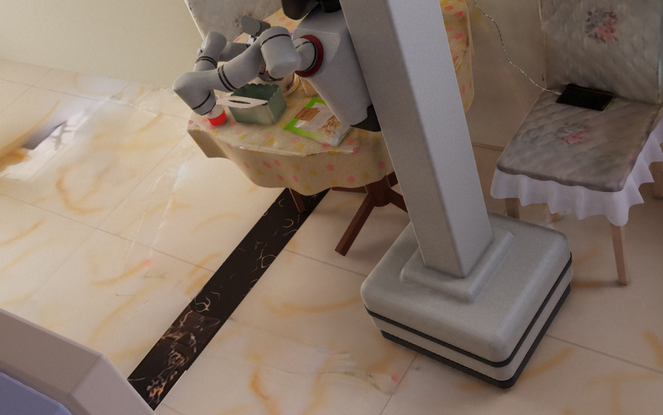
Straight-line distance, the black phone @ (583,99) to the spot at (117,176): 2.43 metres.
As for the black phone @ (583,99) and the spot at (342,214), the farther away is the spot at (342,214).
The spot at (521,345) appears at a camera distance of 2.41 metres.
